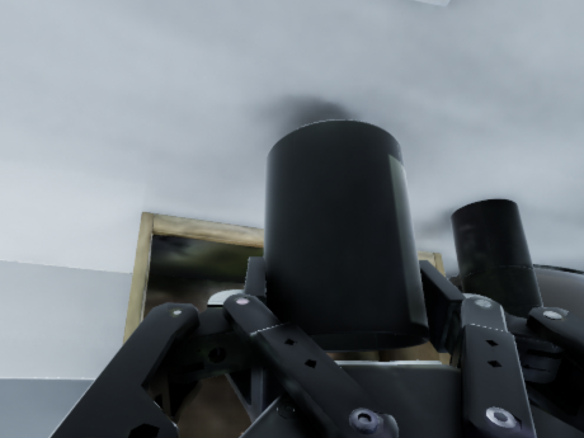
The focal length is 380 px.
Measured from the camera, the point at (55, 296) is 35.4 centimetres away.
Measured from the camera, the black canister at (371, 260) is 12.9 centimetres away.
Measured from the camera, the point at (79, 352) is 34.2 centimetres away.
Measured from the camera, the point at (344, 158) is 14.6 centimetres away.
